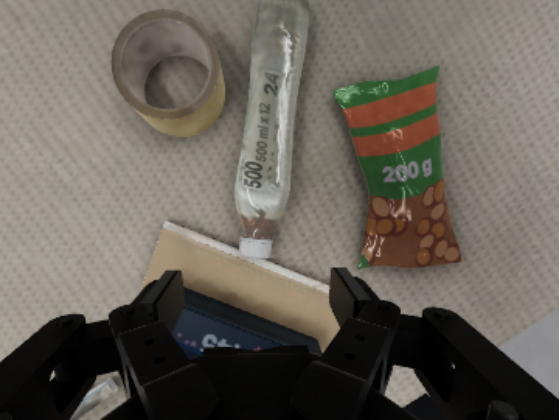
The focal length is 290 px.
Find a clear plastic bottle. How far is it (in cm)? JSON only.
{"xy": [269, 164], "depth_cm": 25.6}
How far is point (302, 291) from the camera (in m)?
0.30
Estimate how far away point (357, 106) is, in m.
0.29
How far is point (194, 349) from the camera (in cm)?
25.7
